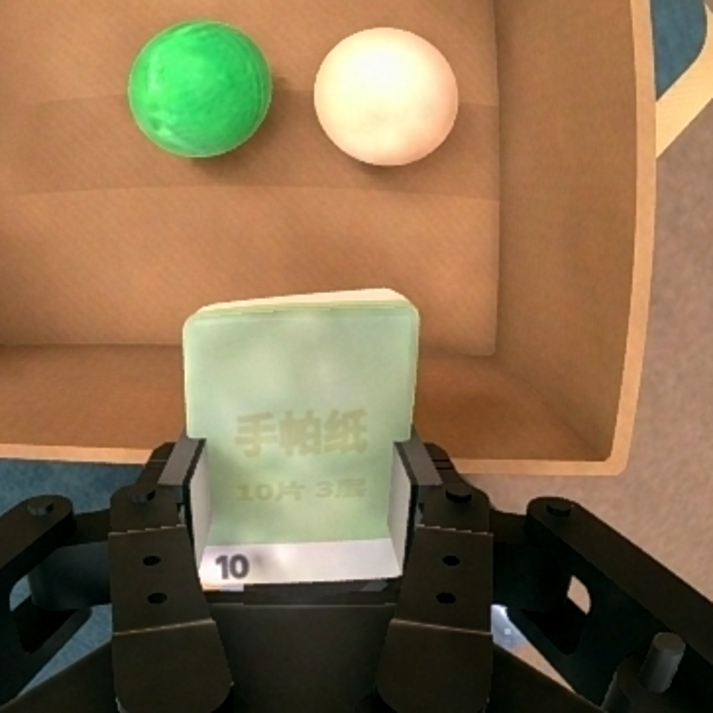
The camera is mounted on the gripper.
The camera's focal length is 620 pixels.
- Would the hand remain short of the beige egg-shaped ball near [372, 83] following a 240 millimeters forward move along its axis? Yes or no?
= No
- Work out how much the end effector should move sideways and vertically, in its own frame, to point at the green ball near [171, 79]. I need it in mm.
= left by 50, then up by 115
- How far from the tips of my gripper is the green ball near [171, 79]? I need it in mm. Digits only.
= 166
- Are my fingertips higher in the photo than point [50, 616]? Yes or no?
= Yes
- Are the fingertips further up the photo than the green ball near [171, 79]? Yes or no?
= No
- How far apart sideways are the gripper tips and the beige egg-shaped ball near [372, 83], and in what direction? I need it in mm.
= right by 28
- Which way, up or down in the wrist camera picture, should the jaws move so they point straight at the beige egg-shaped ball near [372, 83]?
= up
